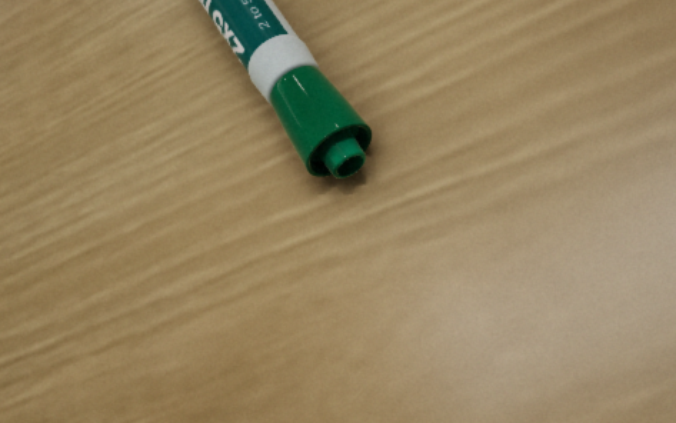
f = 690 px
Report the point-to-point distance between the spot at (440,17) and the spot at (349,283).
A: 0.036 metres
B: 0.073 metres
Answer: B
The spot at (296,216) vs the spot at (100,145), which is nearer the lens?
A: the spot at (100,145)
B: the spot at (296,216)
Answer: B
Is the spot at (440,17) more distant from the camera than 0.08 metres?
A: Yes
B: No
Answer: A
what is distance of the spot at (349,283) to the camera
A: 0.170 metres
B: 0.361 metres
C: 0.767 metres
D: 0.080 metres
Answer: A
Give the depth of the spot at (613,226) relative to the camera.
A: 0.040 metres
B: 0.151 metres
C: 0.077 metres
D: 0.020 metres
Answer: B
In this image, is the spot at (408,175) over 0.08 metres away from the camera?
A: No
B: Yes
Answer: B
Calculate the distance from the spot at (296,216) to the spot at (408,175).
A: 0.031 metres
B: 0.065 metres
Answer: A
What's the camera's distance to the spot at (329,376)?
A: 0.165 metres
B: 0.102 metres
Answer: A
